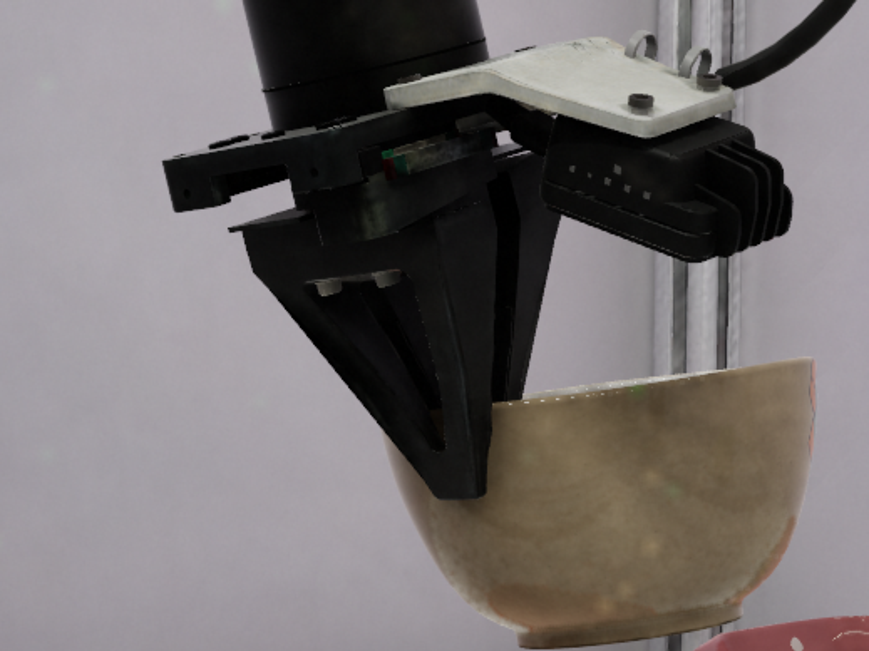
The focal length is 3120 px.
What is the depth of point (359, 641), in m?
1.32
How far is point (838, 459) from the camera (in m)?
1.42
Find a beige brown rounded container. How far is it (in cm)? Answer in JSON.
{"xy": [610, 563], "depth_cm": 78.1}
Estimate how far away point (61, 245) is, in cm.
118.6
